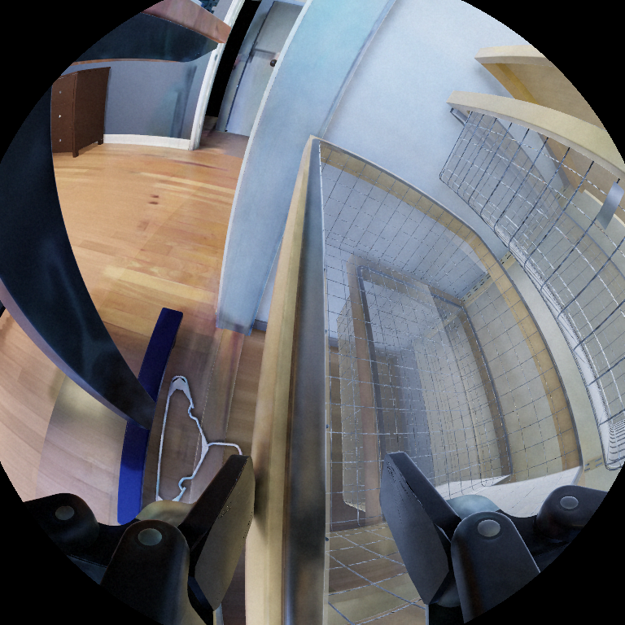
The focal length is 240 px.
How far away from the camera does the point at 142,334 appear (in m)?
0.677

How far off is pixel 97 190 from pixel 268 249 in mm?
1546

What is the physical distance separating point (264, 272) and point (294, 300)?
54.2 cm

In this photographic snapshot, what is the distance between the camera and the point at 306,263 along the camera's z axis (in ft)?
0.338

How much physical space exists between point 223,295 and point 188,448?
1.551 ft

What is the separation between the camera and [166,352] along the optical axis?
2.001 ft

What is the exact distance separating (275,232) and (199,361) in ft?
1.608

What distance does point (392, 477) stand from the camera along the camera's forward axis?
54 mm

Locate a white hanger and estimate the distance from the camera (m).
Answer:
[180,382], 0.640 m

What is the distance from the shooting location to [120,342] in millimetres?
625

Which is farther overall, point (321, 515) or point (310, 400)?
point (310, 400)

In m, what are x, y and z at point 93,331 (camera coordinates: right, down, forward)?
(-0.264, 0.023, 0.201)

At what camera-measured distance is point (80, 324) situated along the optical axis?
0.171 meters

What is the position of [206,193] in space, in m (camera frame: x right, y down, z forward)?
(-0.695, -0.780, 1.321)

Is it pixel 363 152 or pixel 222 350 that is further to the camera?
pixel 222 350

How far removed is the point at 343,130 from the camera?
0.375 m

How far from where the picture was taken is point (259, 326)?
2.837 ft

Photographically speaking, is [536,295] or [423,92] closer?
[423,92]
